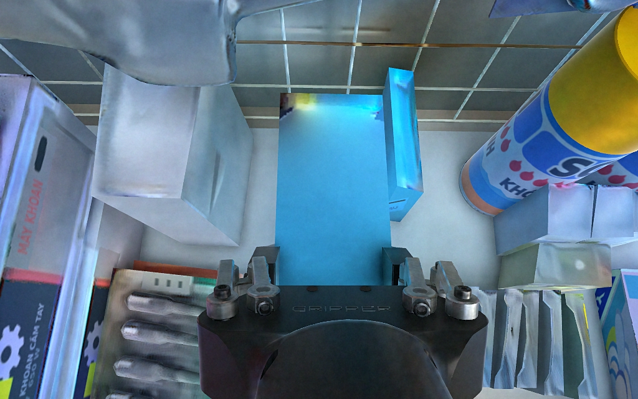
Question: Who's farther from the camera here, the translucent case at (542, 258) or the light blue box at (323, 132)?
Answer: The translucent case

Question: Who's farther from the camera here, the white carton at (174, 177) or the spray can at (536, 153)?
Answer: The spray can

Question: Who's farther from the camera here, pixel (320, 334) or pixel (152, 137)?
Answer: Pixel (152, 137)

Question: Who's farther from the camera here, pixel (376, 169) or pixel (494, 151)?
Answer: Pixel (494, 151)

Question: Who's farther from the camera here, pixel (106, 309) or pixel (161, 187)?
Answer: Pixel (106, 309)

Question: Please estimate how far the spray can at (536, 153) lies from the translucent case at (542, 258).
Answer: About 0.081 metres

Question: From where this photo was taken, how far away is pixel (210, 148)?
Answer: About 0.258 metres

